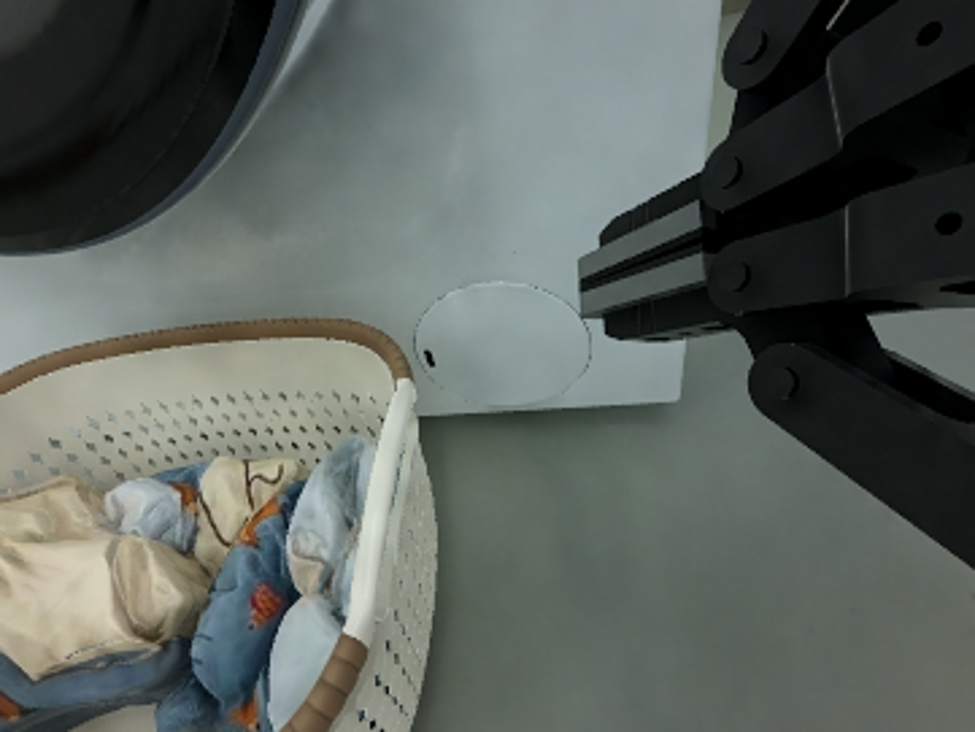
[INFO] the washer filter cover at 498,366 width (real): 4.2 inches
